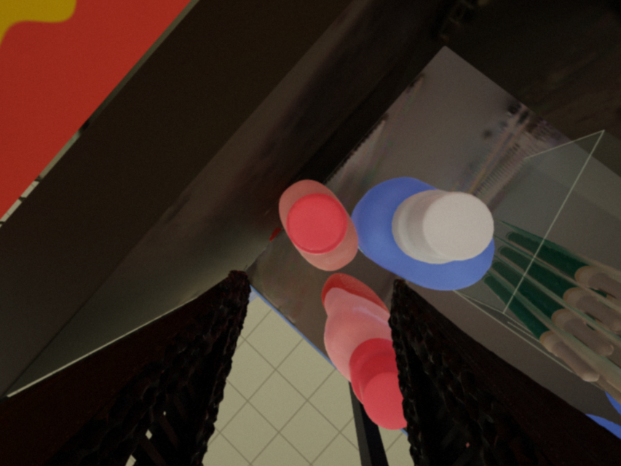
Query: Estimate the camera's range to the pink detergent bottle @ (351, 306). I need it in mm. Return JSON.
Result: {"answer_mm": 180}
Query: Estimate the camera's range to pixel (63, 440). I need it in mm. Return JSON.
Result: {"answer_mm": 34}
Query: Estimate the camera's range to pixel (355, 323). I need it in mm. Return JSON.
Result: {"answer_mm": 158}
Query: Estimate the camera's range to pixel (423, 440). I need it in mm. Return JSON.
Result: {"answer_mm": 69}
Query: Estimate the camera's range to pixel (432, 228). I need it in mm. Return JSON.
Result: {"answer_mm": 139}
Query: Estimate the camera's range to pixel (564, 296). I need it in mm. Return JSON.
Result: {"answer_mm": 199}
